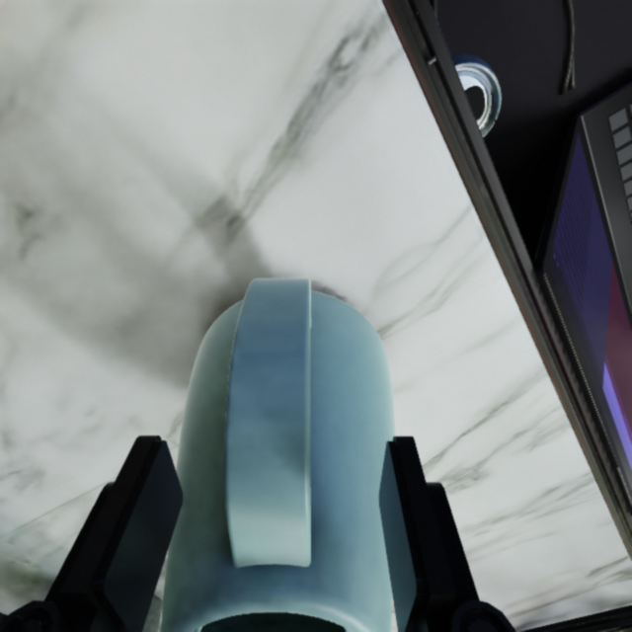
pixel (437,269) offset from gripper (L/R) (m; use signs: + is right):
0.093
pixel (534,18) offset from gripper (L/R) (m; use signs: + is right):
0.209
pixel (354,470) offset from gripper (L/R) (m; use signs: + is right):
0.028
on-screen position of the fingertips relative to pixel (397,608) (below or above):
above
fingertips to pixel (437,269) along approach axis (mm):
152
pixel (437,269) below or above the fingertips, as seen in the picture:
above
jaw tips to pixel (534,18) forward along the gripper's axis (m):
0.353
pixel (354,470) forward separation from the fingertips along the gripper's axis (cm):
2.4
